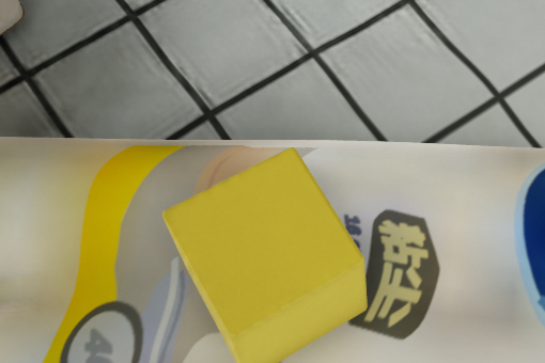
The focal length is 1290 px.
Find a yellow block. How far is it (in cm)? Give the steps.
Position in the image: (271, 264)
Edges: (202, 297), (342, 223)
Apparent size = sqrt((342 - 202)**2 + (297 - 223)**2) = 158 px
Physical size ~ 3.6 cm
Distance = focal length * physical size / apparent size = 1290 * 3.6 / 158 = 29.4 cm
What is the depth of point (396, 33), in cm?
41.6
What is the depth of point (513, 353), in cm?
32.0
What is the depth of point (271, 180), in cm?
30.0
